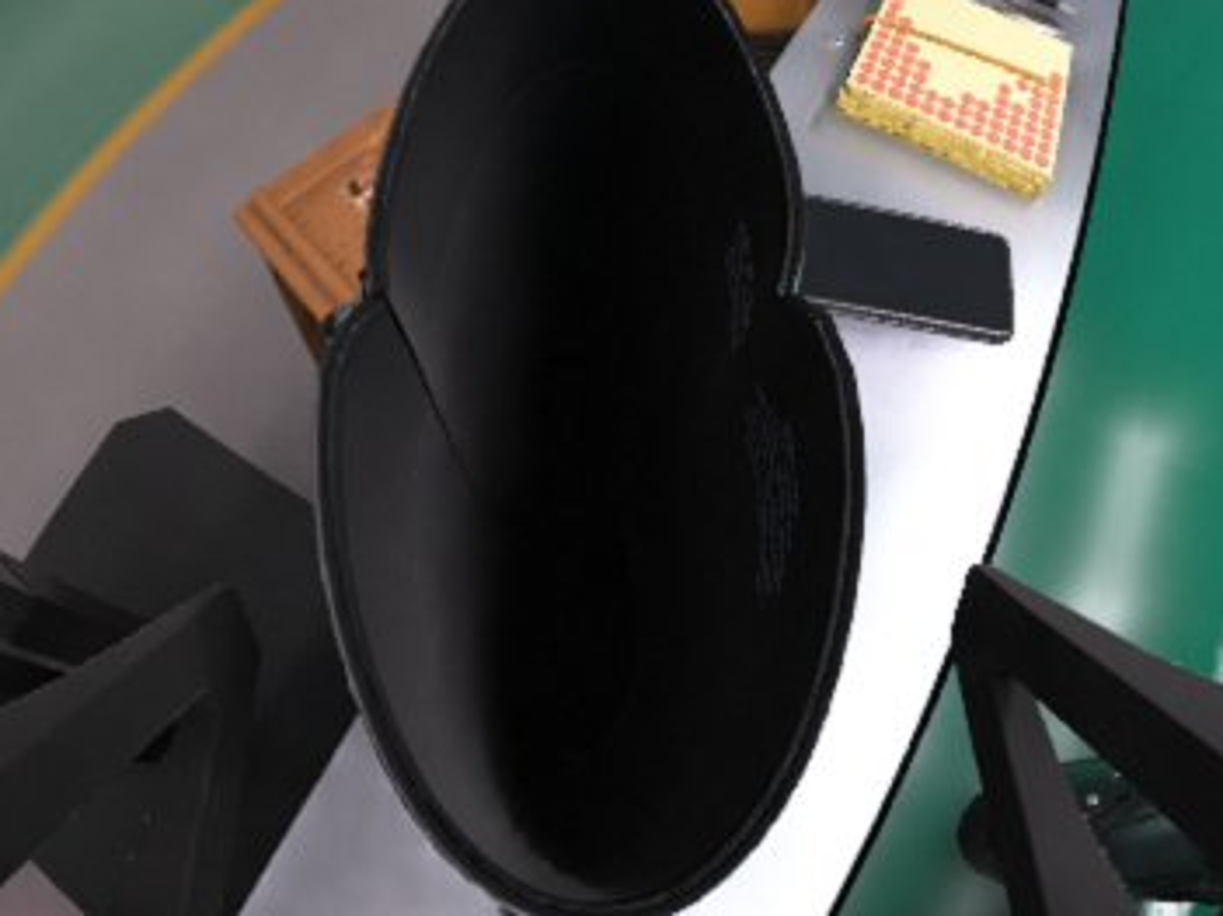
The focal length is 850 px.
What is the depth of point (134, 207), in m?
1.471
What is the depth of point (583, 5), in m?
0.150
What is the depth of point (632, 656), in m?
0.356
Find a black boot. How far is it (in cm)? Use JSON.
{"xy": [639, 221], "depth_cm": 18.9}
